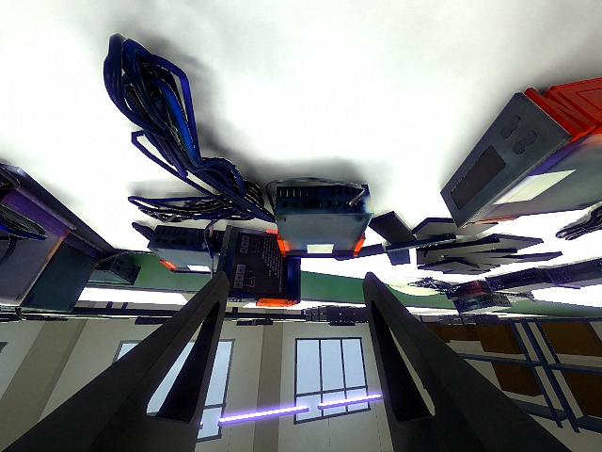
1. On which side, left or right, of the fingers is the black block at <464, 265>? Return JSON.
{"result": "right"}
2. Find the left/right offset of the gray controller at <340, 221> relative to the tips of the gripper. (Unit: millimetres) Return JSON. Use signs: + is right.
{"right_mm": 34}
3. Tell me the sideways distance I'd have to cover to line up with the point at <303, 260>. (Unit: millimetres) Return JSON. Use signs: + is right.
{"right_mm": 7}
4. What forward advance puts the fingertips level with the black block at <464, 265>? (Unit: millimetres) Return JSON.
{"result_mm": 114}
5. Is the point at <2, 271> less than 100 mm from where the fingers end? Return JSON.
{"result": false}
6. Where does the point at <0, 34> sit, left or right, with respect to the gripper? Return JSON.
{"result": "left"}
7. please estimate depth for the gray controller at <340, 221>
(Unit: millimetres) Return JSON.
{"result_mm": 143}
